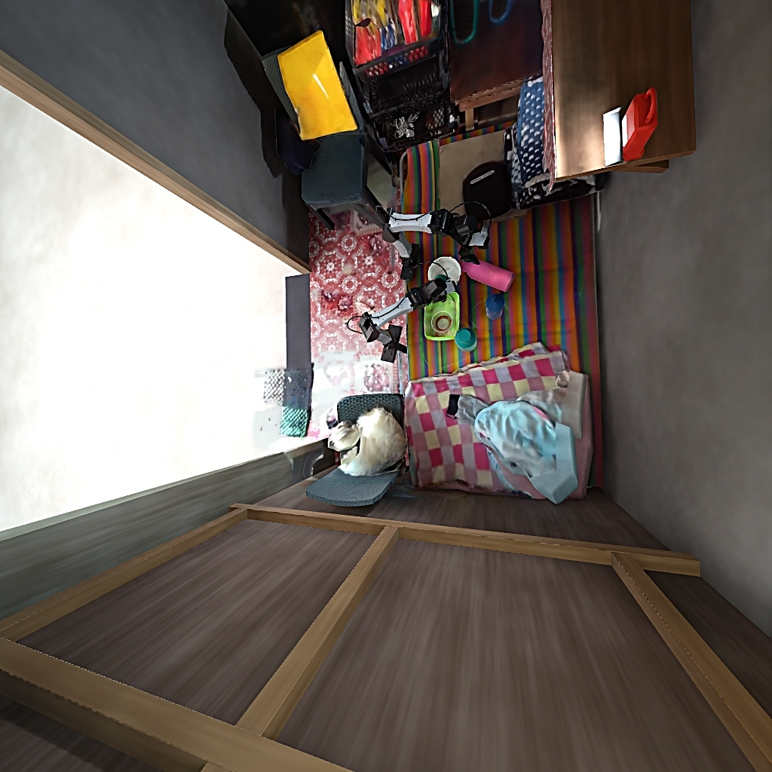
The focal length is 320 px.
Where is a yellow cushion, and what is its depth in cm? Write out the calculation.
Pixel: (324, 93)
Edge pixels: (288, 97), (339, 79)
Span in pixels = sqrt((339 - 288)**2 + (97 - 79)**2) = 54 px
True span ~ 27.1 cm
Distance = focal length * true span / span in pixels = 320 * 27.1 / 54 = 160.6 cm
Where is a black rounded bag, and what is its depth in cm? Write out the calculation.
Pixel: (485, 181)
Edge pixels: (462, 192), (509, 188)
Span in pixels = sqrt((509 - 462)**2 + (192 - 188)**2) = 47 px
True span ~ 22.4 cm
Distance = focal length * true span / span in pixels = 320 * 22.4 / 47 = 152.5 cm
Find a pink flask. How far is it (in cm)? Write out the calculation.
Pixel: (495, 279)
Edge pixels: (461, 263), (511, 283)
Span in pixels = sqrt((511 - 461)**2 + (283 - 263)**2) = 54 px
True span ~ 26.8 cm
Distance = focal length * true span / span in pixels = 320 * 26.8 / 54 = 158.8 cm
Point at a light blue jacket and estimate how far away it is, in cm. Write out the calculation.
Pixel: (545, 441)
Edge pixels: (499, 459), (537, 408)
Span in pixels = sqrt((537 - 499)**2 + (459 - 408)**2) = 64 px
True span ~ 27.9 cm
Distance = focal length * true span / span in pixels = 320 * 27.9 / 64 = 139.5 cm
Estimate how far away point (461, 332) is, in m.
1.442
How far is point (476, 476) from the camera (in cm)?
154.1
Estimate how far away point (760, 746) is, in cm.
41.2
